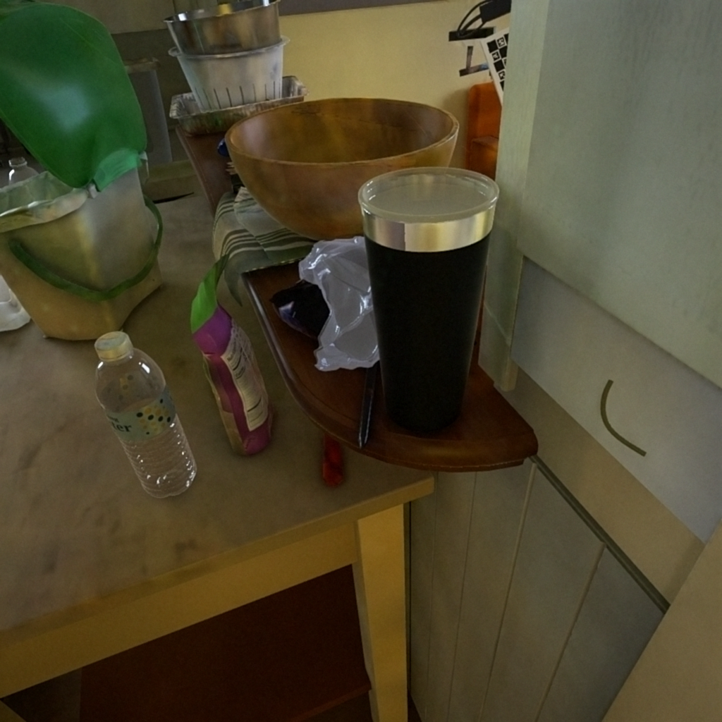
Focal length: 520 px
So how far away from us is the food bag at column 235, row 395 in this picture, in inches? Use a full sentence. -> By my estimate, the food bag at column 235, row 395 is 22.1 inches from the camera.
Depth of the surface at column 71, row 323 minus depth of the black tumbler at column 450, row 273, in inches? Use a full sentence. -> The surface at column 71, row 323 is farther from the camera than the black tumbler at column 450, row 273 by 19.0 inches.
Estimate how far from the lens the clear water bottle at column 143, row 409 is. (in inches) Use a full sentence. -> In camera coordinates, the clear water bottle at column 143, row 409 has a depth of 19.1 inches.
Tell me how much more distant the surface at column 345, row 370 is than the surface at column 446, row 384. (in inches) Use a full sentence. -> Taking the surface at column 446, row 384 as the reference, the surface at column 345, row 370 is farther away by 4.0 inches.
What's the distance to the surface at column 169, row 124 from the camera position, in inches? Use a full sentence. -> Seen from the camera, the surface at column 169, row 124 lies at a depth of 77.3 inches.
